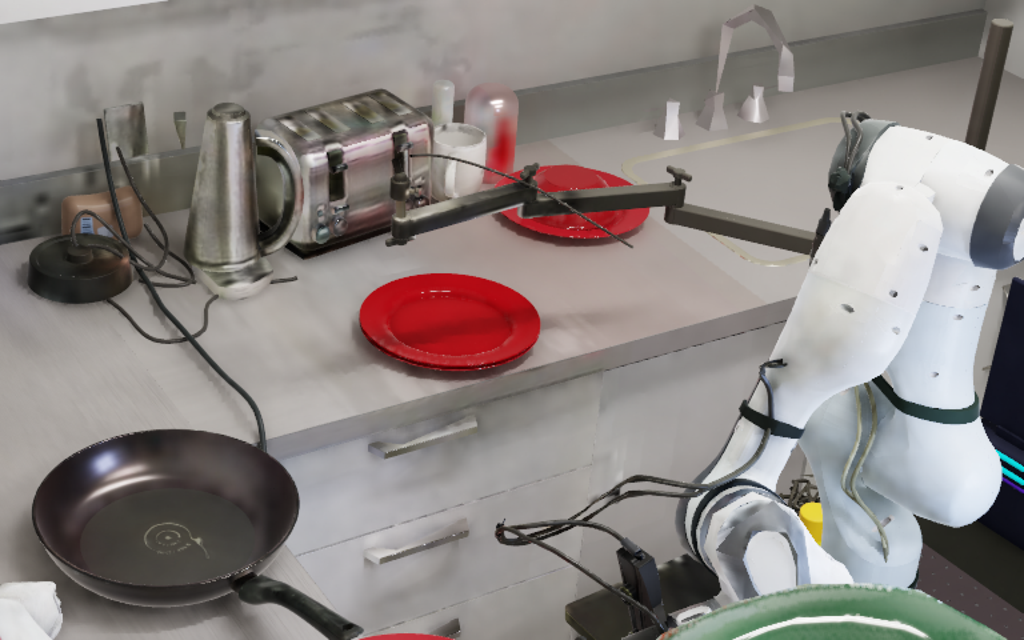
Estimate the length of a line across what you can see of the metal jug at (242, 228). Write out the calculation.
Physical size ≈ 25.7 cm
Endpoints: (230, 299), (260, 129)
Size in the image = √((260 − 230)² + (299 − 129)²) = 173 px
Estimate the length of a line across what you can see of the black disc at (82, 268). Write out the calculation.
Physical size ≈ 14.8 cm
Endpoints: (28, 268), (132, 268)
Size in the image = 132 − 28 = 104 px
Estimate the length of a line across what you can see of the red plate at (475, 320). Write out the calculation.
Physical size ≈ 26.2 cm
Endpoints: (360, 320), (540, 320)
Size in the image = 540 − 360 = 180 px
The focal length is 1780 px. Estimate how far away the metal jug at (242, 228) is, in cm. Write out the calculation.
Distance = focal length × physical size ÷ size in the image = 1780 × 25.7 ÷ 173 = 264.4 cm
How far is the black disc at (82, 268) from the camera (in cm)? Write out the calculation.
Distance = focal length × physical size ÷ size in the image = 1780 × 14.8 ÷ 104 = 253.3 cm
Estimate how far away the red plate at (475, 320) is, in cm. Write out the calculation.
Distance = focal length × physical size ÷ size in the image = 1780 × 26.2 ÷ 180 = 259.1 cm
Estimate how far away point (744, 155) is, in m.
3.209
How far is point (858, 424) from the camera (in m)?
1.920
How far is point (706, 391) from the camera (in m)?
2.796
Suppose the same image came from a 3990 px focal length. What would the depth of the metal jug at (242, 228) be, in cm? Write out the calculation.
Distance = focal length × physical size ÷ size in the image = 3990 × 25.7 ÷ 173 = 592.7 cm
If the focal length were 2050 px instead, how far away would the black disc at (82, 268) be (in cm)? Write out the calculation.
Distance = focal length × physical size ÷ size in the image = 2050 × 14.8 ÷ 104 = 291.7 cm
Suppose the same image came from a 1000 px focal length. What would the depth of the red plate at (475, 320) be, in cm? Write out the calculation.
Distance = focal length × physical size ÷ size in the image = 1000 × 26.2 ÷ 180 = 145.6 cm
